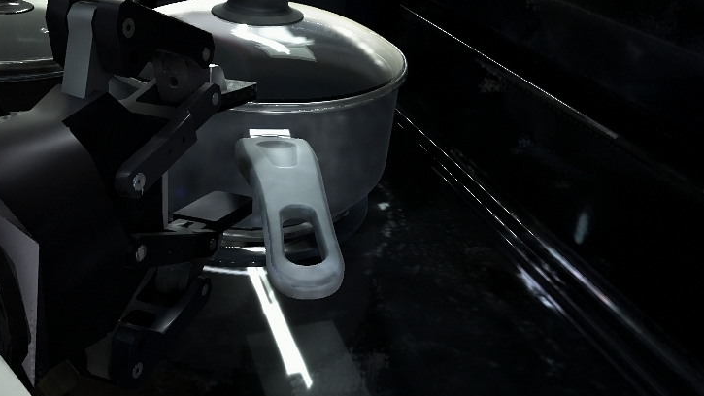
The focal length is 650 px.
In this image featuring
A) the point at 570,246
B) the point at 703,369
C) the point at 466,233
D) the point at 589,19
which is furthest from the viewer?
the point at 466,233

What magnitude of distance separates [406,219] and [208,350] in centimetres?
17.6

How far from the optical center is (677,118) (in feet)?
1.008

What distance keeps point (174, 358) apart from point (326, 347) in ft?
0.242

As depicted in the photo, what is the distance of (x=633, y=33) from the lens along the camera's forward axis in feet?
1.031

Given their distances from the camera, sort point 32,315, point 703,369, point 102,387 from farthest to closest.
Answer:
point 703,369 > point 102,387 > point 32,315

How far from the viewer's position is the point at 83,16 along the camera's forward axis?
0.195m

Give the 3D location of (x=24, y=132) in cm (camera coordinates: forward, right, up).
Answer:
(17.3, -8.7, 1.8)

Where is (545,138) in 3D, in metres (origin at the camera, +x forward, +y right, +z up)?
(0.406, 0.120, 0.037)

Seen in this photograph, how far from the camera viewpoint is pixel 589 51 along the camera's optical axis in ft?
1.149

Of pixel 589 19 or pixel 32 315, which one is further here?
pixel 589 19

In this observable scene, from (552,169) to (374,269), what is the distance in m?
0.127

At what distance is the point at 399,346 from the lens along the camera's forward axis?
0.332m

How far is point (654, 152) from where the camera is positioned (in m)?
0.337

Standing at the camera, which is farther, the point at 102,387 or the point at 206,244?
the point at 102,387

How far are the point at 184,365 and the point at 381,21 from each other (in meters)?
0.386

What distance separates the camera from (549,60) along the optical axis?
0.391 metres

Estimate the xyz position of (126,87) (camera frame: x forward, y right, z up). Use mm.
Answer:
(358, -125, 61)

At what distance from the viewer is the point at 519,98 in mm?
425

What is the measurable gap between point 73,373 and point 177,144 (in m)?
0.083

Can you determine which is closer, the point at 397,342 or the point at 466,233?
the point at 397,342

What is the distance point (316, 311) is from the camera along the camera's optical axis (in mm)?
350

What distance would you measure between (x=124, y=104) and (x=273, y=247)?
8.2cm
